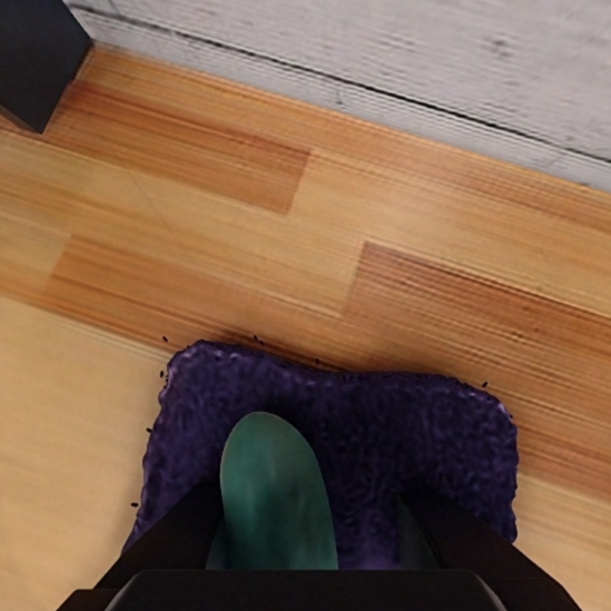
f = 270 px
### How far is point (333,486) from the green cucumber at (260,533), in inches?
Approx. 1.1 inches.

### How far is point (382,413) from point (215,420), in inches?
Approx. 1.9 inches.

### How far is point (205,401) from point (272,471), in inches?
Approx. 1.3 inches.

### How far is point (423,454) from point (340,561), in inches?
Approx. 1.4 inches.

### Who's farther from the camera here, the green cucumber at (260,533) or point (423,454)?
Point (423,454).

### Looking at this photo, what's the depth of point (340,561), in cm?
Approx. 7.6 centimetres.

